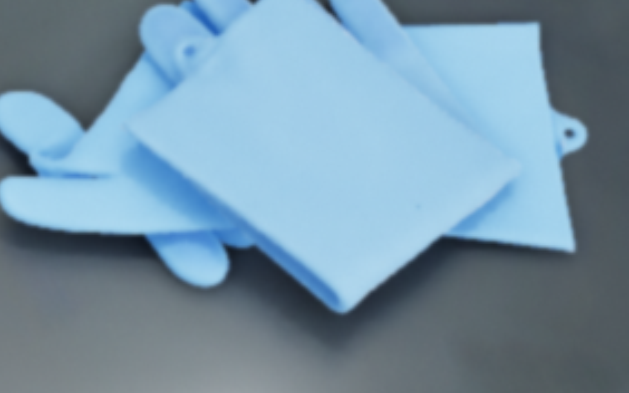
Q: Less than 100 cm from the camera: is that where the spot at column 92, row 360 is?
A: yes
Q: How far away does the folded blue silicone glove near column 351, row 123 sit from the point where this was shot (centimeters)?
A: 77.7 cm
Q: Give me the depth of the spot at column 192, row 255. Give it in centimeters.
A: 76.1 cm
Q: What depth would a depth sensor at the camera report for the spot at column 132, row 199 (centimeters)?
A: 75.9 cm
Q: What distance separates the spot at column 132, row 199 from the folded blue silicone glove near column 351, row 123 (centimeters)?
A: 10.7 cm
Q: What's the camera's distance to the spot at column 552, row 68 (centimeters)?
A: 85.3 cm
